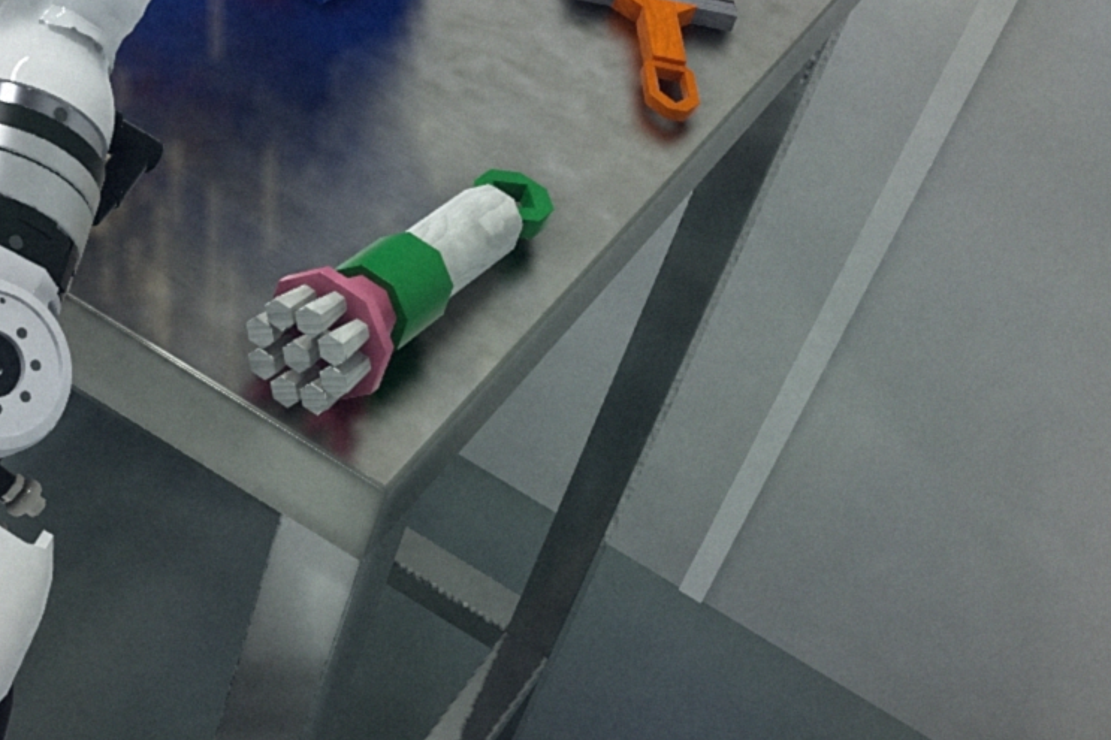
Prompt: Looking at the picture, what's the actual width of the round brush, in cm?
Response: roughly 5.0 cm

